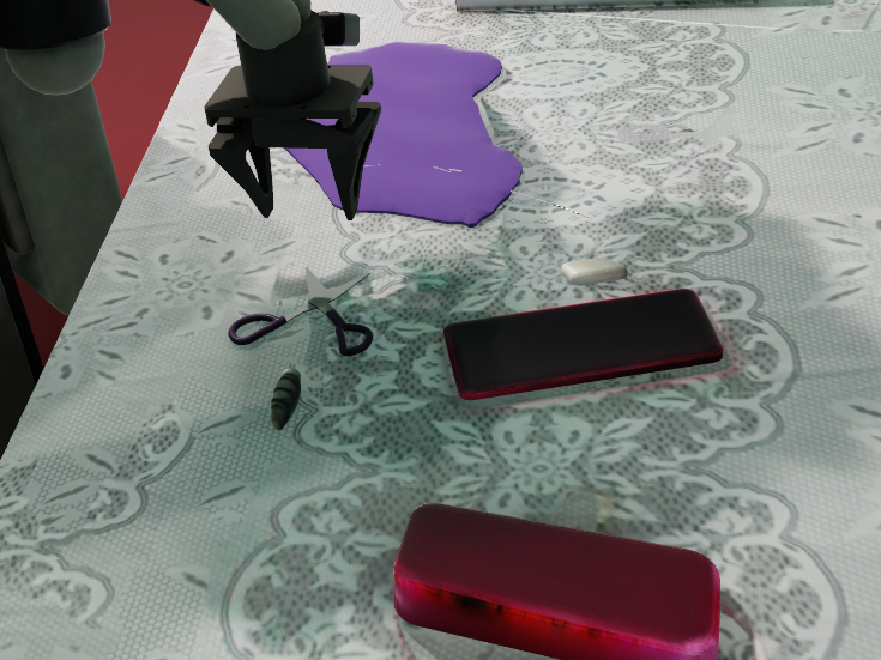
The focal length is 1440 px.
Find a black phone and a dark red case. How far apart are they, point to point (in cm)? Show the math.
Black phone: pixel (532, 352), depth: about 94.1 cm
Dark red case: pixel (529, 576), depth: about 74.5 cm
Offset in the image plane: about 12.0 cm
Depth offset = 94.1 - 74.5 = 19.6 cm
Straight-line distance = sqrt(offset in the image plane^2 + depth offset^2) = sqrt(12.0^2 + 19.6^2) = 23.0 cm
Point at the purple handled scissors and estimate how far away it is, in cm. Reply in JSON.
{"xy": [320, 300], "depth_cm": 104.5}
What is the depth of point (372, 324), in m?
1.02
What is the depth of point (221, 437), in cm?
94.0
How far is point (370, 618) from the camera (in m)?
0.79
